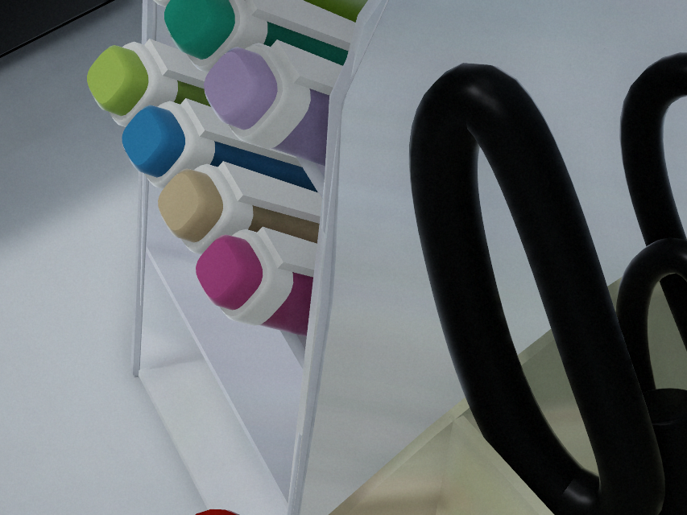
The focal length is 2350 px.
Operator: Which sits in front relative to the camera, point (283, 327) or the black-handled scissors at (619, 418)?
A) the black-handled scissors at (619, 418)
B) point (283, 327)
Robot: A
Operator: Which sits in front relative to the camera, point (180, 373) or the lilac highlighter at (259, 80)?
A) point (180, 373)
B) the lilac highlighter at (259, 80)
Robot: B
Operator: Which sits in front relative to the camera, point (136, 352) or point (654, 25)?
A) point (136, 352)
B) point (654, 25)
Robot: B
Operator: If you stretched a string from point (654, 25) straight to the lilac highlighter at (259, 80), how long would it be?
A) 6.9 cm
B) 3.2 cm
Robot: A
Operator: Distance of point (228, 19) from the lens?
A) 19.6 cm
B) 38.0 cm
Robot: B
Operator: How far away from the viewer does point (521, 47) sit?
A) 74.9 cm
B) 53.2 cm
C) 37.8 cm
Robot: C
